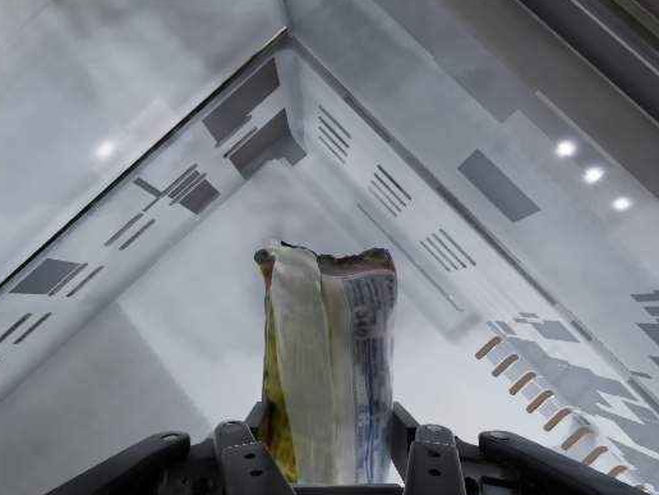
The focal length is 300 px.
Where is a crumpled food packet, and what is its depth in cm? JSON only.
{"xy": [332, 299], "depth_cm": 11.8}
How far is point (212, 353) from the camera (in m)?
0.214
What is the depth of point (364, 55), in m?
0.128
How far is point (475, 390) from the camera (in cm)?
20.7
